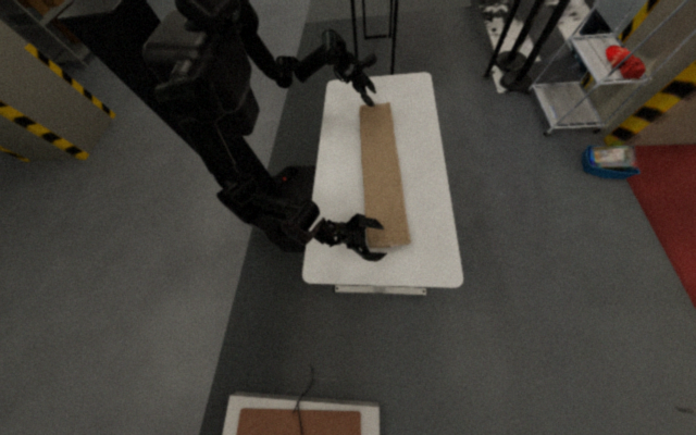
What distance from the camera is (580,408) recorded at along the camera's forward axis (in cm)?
123.6

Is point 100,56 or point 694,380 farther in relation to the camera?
point 694,380

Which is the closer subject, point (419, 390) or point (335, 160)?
point (335, 160)

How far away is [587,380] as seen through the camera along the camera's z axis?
4.204ft

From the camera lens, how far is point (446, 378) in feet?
4.441

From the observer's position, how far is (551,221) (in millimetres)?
1677

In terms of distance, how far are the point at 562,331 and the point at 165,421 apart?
2.449 m

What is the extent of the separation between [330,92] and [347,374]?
66.21 inches

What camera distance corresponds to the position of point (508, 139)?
6.632 feet

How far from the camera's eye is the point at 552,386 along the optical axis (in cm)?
128.6

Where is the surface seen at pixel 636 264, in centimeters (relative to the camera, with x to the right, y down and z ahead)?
(184.9, 30.3, 149.6)

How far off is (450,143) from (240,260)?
2027 mm

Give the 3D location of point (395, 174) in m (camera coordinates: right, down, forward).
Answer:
(0.213, -0.193, 1.051)

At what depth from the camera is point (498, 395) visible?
129.6cm

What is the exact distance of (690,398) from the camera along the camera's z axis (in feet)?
3.953

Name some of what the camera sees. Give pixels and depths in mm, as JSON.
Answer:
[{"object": "container", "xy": [593, 163], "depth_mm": 1777}, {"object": "rack", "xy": [598, 79], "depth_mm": 1572}, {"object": "tan towel", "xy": [381, 132], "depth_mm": 1165}]

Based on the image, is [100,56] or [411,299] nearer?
[100,56]

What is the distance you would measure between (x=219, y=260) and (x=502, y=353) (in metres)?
2.035
